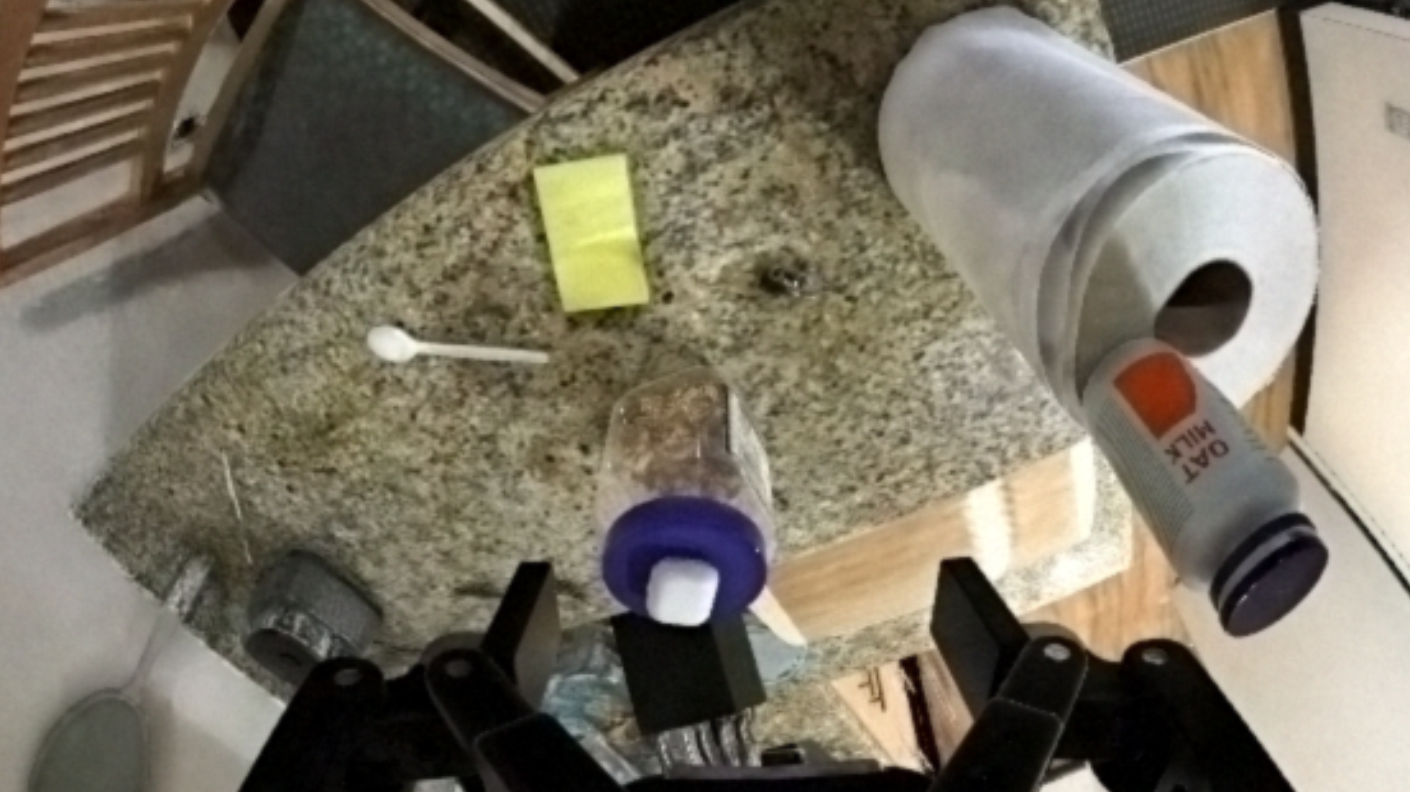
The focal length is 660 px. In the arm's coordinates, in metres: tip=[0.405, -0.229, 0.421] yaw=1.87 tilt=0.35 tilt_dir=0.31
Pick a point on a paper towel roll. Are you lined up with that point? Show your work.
Paper towel roll: pixel (1166, 249)
Spot straight below the gripper: (722, 171)
Gap right in the image ≈ 0.149 m
Gap up in the image ≈ 0.058 m, ignoring height (the point only appears below the landing spot because of the viewpoint)
Image right, in the arm's axes = (cos(yaw), sin(yaw)) = (cos(1.87), sin(1.87)) = (-0.295, 0.956)
Image up, in the arm's axes = (-sin(yaw), cos(yaw)) = (-0.956, -0.295)
Move = gap right × image right + gap up × image up = 0.149 × (-0.295, 0.956) + 0.058 × (-0.956, -0.295) = (-0.099, 0.125) m
Target = tip + move = (0.405, -0.229) + (-0.099, 0.125) = (0.306, -0.104) m
Length of the move = √((-0.099)² + 0.125²) = 0.159 m
Lined up (within 0.02 m)? 0.159 ≥ 0.02, so no
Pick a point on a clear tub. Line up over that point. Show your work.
Clear tub: pixel (685, 410)
Spot straight below the gripper: (722, 171)
Gap right in the image ≈ -0.028 m
Gap up in the image ≈ -0.159 m
Image right, in the arm's axes = (cos(yaw), sin(yaw)) = (cos(1.87), sin(1.87)) = (-0.295, 0.956)
Image up, in the arm's axes = (-sin(yaw), cos(yaw)) = (-0.956, -0.295)
Move = gap right × image right + gap up × image up = -0.028 × (-0.295, 0.956) + (-0.159) × (-0.956, -0.295) = (0.160, 0.020) m
Target = tip + move = (0.405, -0.229) + (0.160, 0.020) = (0.565, -0.209) m
Length of the move = √(0.160² + 0.020²) = 0.161 m
Lined up to begin with (within 0.02 m)? 0.161 ≥ 0.02, so no
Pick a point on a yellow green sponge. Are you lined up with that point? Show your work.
Yellow green sponge: pixel (609, 243)
Spot straight below the gripper: (722, 171)
Gap right in the image ≈ -0.081 m
Gap up in the image ≈ -0.047 m
Image right, in the arm's axes = (cos(yaw), sin(yaw)) = (cos(1.87), sin(1.87)) = (-0.295, 0.956)
Image up, in the arm's axes = (-sin(yaw), cos(yaw)) = (-0.956, -0.295)
Move = gap right × image right + gap up × image up = -0.081 × (-0.295, 0.956) + (-0.047) × (-0.956, -0.295) = (0.069, -0.064) m
Target = tip + move = (0.405, -0.229) + (0.069, -0.064) = (0.474, -0.293) m
Length of the move = √(0.069² + (-0.064)²) = 0.094 m
Lined up (within 0.02 m)? 0.094 ≥ 0.02, so no
